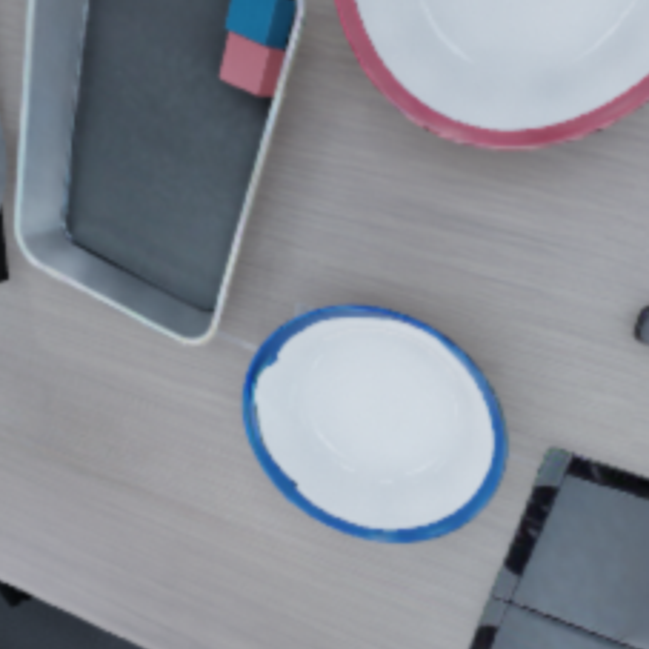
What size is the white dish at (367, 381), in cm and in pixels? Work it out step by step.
Actual size: about 14.3 cm
Opposite edges: (243, 424), (506, 424)
Size in the image = 506 - 243 = 263 px
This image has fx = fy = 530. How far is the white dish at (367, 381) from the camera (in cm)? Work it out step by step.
Distance from the camera = focal length * actual size / size in the image = 530 * 14.3 / 263 = 28.8 cm
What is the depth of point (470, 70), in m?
0.225
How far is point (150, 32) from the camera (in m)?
0.262
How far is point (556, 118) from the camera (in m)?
0.204
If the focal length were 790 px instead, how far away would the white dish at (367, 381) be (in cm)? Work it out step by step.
Distance from the camera = focal length * actual size / size in the image = 790 * 14.3 / 263 = 43.0 cm
